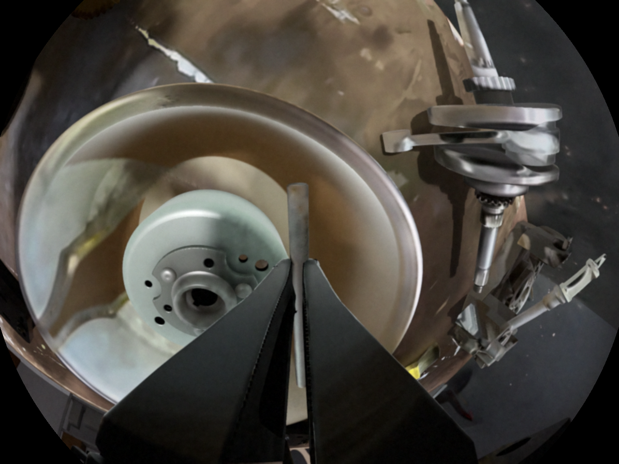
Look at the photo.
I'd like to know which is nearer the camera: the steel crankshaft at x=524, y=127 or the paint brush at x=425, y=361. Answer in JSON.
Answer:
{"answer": "steel crankshaft"}
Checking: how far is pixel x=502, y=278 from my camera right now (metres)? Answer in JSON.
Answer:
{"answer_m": 0.241}
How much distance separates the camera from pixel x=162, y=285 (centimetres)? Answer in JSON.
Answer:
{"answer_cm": 9.8}
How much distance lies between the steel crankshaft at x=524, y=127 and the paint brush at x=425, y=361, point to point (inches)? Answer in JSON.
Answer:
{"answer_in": 14.1}
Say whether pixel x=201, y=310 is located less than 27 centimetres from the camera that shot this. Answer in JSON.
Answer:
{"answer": true}
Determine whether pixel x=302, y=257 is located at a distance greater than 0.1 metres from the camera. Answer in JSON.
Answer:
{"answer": false}
